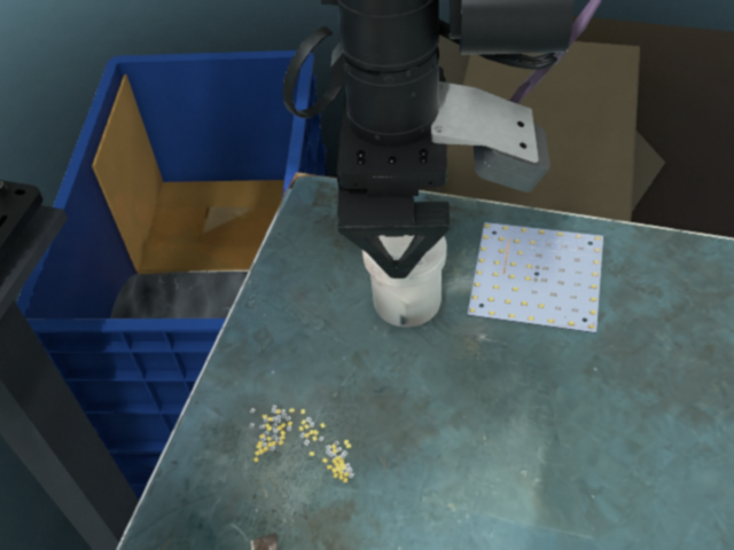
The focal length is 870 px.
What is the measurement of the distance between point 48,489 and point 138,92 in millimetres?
604

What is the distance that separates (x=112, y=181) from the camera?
1197mm

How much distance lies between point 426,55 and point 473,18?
38mm

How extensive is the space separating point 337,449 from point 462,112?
0.825ft

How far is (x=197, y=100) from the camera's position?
4.229ft

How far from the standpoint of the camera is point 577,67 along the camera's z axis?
1.343 m

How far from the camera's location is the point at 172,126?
1331 mm

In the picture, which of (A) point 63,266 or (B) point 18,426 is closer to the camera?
(B) point 18,426

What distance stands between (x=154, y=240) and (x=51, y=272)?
1.064ft

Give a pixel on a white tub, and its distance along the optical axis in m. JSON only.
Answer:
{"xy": [399, 313], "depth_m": 0.666}

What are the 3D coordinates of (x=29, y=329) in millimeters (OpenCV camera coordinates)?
(-308, 50, 788)

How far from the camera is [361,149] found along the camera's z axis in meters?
0.530

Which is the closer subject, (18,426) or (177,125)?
(18,426)

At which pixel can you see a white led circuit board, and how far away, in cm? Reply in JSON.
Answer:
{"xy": [496, 282], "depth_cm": 70.4}

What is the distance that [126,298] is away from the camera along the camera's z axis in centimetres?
118.2

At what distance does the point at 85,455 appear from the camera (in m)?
0.925

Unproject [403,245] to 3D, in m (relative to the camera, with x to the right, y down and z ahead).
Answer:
(0.027, -0.022, 0.641)

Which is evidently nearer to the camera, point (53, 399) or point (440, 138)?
point (440, 138)

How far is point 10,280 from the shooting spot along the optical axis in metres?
0.718
